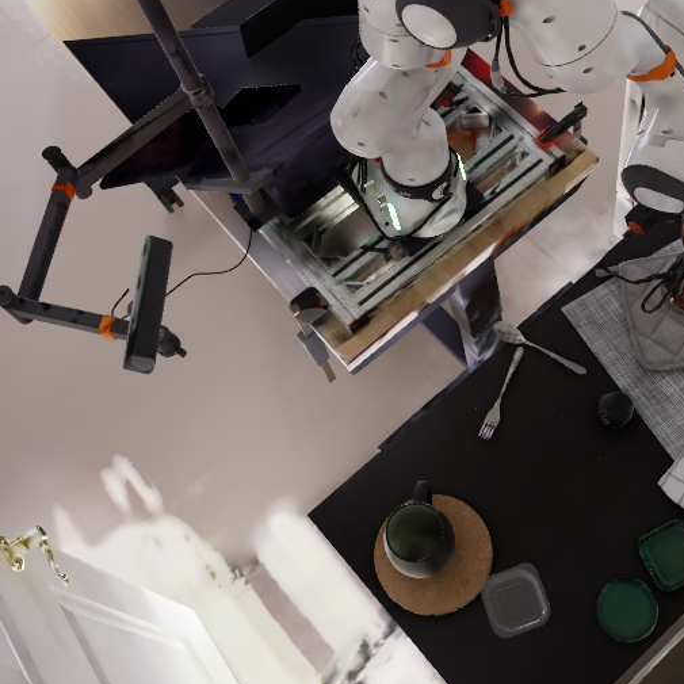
How much is the width of the black mug seen at [413, 539]? Report lengths in meters.

I'd say 0.10 m.

Does the small clear plastic tub seen at [507, 591] surpass 0.17 m in width? True or false?

false

The silver spoon seen at [508, 329] vs the round green lid seen at [616, 612], which is nearer the lens?

The round green lid, I think.

